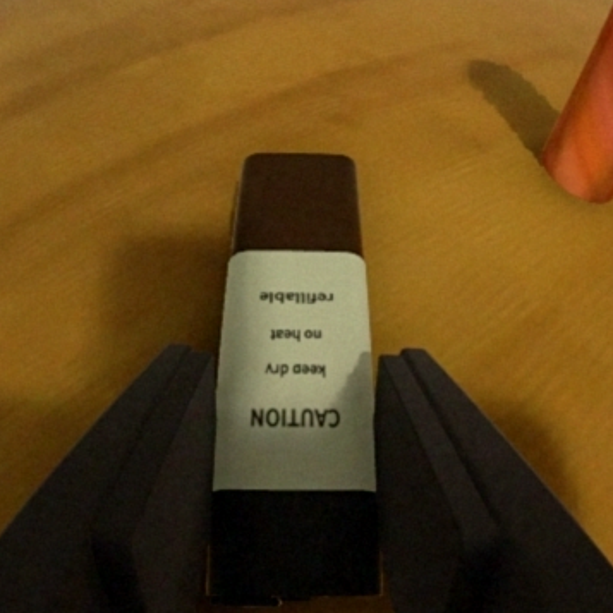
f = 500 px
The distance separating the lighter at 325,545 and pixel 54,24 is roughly 232 mm.
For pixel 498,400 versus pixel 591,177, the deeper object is pixel 591,177.
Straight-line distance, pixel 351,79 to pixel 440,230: 67 mm.
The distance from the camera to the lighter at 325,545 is 60 mm.
